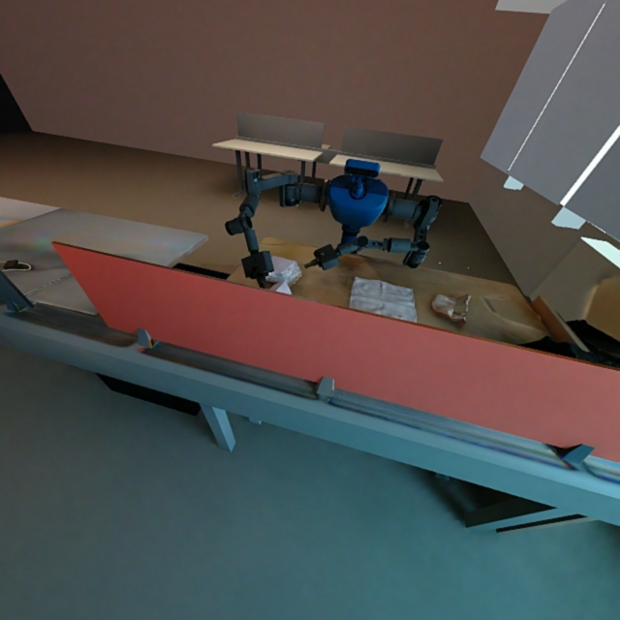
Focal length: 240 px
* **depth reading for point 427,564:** 40.2 inches.
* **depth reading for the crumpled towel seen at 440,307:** 43.8 inches.
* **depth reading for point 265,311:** 22.0 inches.
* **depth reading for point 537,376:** 19.3 inches.
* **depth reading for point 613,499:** 24.4 inches.
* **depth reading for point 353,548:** 40.8 inches.
